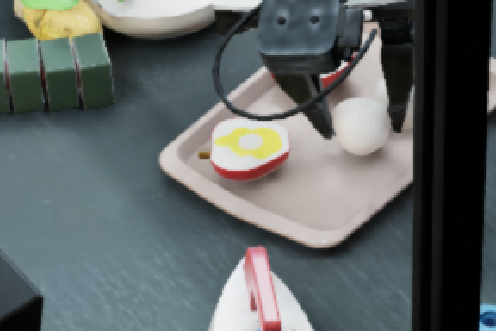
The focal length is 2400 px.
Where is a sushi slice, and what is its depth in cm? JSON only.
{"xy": [23, 87], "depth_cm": 163.0}
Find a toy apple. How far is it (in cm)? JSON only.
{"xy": [236, 138], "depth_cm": 156.8}
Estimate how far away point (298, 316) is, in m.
1.44
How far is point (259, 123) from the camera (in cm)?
157.7
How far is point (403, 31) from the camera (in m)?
1.49
